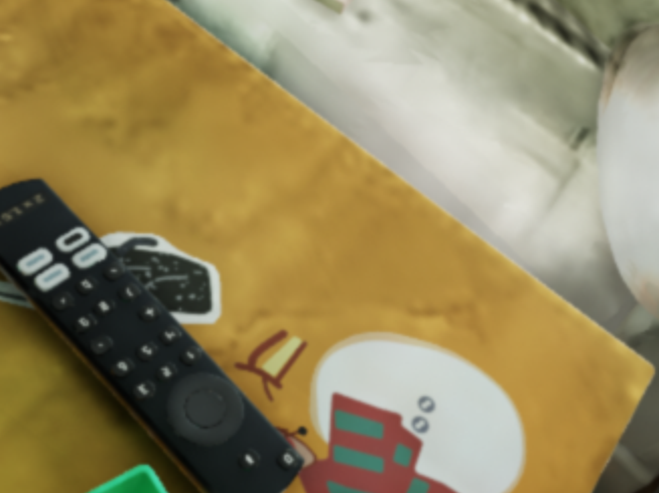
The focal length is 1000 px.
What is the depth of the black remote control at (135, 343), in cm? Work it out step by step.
True span: about 3.7 cm
Endpoints: (98, 377), (169, 313)
Span in the image = sqrt((169 - 98)^2 + (377 - 313)^2) = 96 px
Distance = focal length * true span / span in the image = 1000 * 3.7 / 96 = 38.5 cm
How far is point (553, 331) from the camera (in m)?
0.451
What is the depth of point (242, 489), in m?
0.352
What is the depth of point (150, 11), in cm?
46.0
